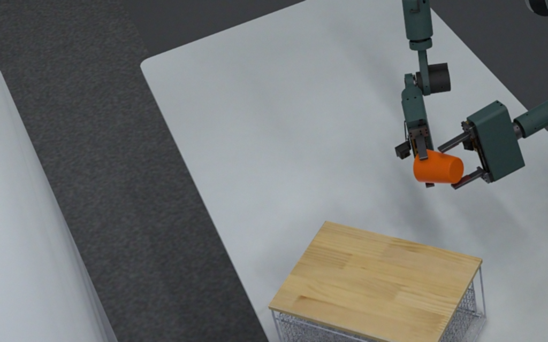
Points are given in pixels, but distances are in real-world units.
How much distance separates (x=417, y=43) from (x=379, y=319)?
64.2 cm

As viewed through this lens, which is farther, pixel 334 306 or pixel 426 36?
pixel 426 36

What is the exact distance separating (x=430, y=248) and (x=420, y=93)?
367mm

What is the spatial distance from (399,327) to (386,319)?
33 millimetres

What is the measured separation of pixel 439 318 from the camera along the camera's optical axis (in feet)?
7.32

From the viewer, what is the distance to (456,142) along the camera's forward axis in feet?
7.60

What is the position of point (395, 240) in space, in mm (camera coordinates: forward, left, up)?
(2414, -256, -146)

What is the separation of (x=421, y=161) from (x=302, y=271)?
1.105 ft

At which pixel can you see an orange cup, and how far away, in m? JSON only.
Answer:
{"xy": [442, 172], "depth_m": 2.319}

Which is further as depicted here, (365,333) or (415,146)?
(415,146)

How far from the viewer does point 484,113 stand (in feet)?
7.60

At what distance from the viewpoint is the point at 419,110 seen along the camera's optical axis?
239.5 centimetres

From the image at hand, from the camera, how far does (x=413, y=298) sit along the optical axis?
7.488ft

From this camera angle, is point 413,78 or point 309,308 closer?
point 309,308

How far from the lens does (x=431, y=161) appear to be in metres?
2.34

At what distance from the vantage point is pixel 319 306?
2314 millimetres

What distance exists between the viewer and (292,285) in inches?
93.47

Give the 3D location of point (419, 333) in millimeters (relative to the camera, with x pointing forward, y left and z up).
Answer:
(2213, -280, -313)
